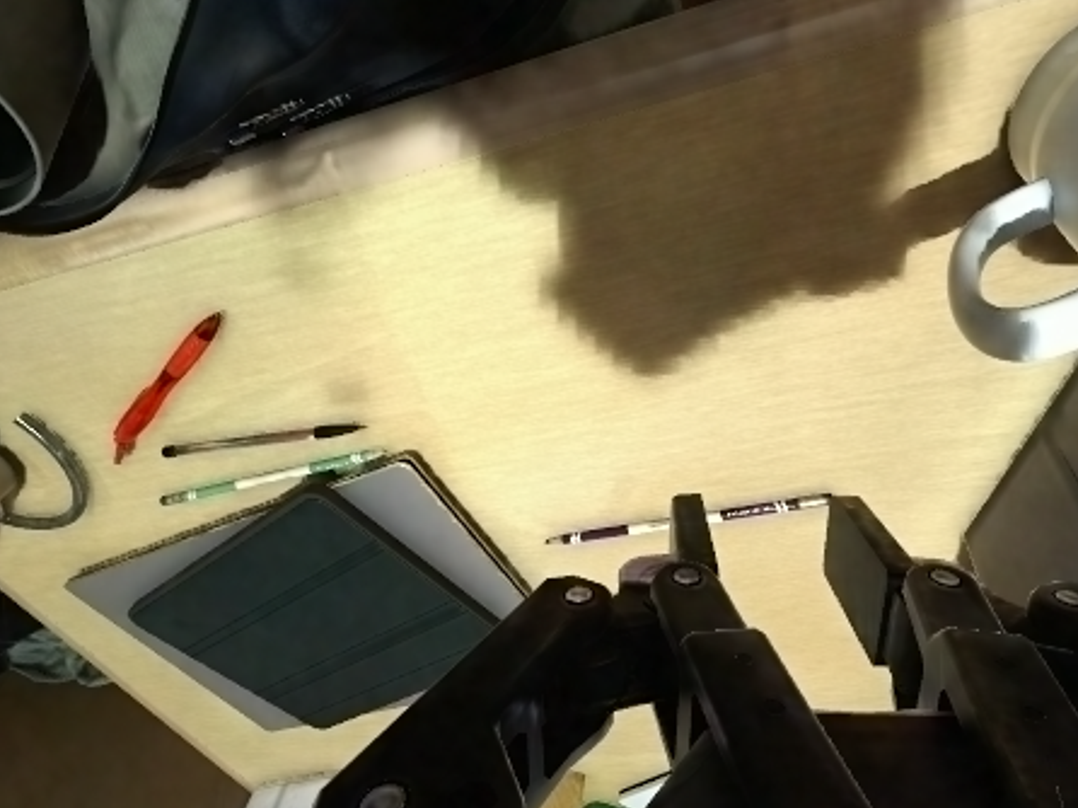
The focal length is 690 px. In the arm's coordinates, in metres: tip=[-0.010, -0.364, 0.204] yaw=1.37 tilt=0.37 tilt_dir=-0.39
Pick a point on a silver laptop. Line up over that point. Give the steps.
Silver laptop: pixel (404, 511)
Going straight down, the gripper lands at: (730, 218)
Offset right in the picture ≈ -0.185 m
Offset up in the picture ≈ -0.187 m
Picture right, in the arm's axes = (cos(yaw), sin(yaw)) = (cos(1.37), sin(1.37)) = (0.199, 0.980)
Picture up, in the arm's axes = (-sin(yaw), cos(yaw)) = (-0.980, 0.199)
Move = offset right · picture right + offset up · picture up = -0.185 · (0.199, 0.980) + (-0.187) · (-0.980, 0.199) = (0.146, -0.219) m
Goal = tip + move = (-0.010, -0.364) + (0.146, -0.219) = (0.136, -0.583) m
Distance to move = √(0.146² + (-0.219)²) = 0.263 m
Lined up already (within 0.02 m)? 0.263 ≥ 0.02, so no
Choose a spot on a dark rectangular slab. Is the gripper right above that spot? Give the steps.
Dark rectangular slab: pixel (329, 639)
Going straight down, the gripper lands at: (730, 218)
Offset right in the picture ≈ -0.267 m
Offset up in the picture ≈ -0.318 m
Picture right, in the arm's axes = (cos(yaw), sin(yaw)) = (cos(1.37), sin(1.37)) = (0.199, 0.980)
Picture up, in the arm's axes = (-sin(yaw), cos(yaw)) = (-0.980, 0.199)
Move = offset right · picture right + offset up · picture up = -0.267 · (0.199, 0.980) + (-0.318) · (-0.980, 0.199) = (0.259, -0.325) m
Goal = tip + move = (-0.010, -0.364) + (0.259, -0.325) = (0.249, -0.689) m
Distance to move = √(0.259² + (-0.325)²) = 0.416 m
Lined up (within 0.02 m)? 0.416 ≥ 0.02, so no
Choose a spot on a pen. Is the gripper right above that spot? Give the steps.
Pen: pixel (315, 434)
Going straight down, the gripper lands at: (730, 218)
Offset right in the picture ≈ -0.236 m
Offset up in the picture ≈ -0.136 m
Picture right, in the arm's axes = (cos(yaw), sin(yaw)) = (cos(1.37), sin(1.37)) = (0.199, 0.980)
Picture up, in the arm's axes = (-sin(yaw), cos(yaw)) = (-0.980, 0.199)
Move = offset right · picture right + offset up · picture up = -0.236 · (0.199, 0.980) + (-0.136) · (-0.980, 0.199) = (0.086, -0.258) m
Goal = tip + move = (-0.010, -0.364) + (0.086, -0.258) = (0.076, -0.622) m
Distance to move = √(0.086² + (-0.258)²) = 0.272 m
Lined up (within 0.02 m)? 0.272 ≥ 0.02, so no
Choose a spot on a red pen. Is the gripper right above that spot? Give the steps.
Red pen: pixel (136, 417)
Going straight down, the gripper lands at: (730, 218)
Offset right in the picture ≈ -0.345 m
Offset up in the picture ≈ -0.126 m
Picture right, in the arm's axes = (cos(yaw), sin(yaw)) = (cos(1.37), sin(1.37)) = (0.199, 0.980)
Picture up, in the arm's axes = (-sin(yaw), cos(yaw)) = (-0.980, 0.199)
Move = offset right · picture right + offset up · picture up = -0.345 · (0.199, 0.980) + (-0.126) · (-0.980, 0.199) = (0.055, -0.363) m
Goal = tip + move = (-0.010, -0.364) + (0.055, -0.363) = (0.045, -0.727) m
Distance to move = √(0.055² + (-0.363)²) = 0.367 m
Lined up (within 0.02 m)? 0.367 ≥ 0.02, so no
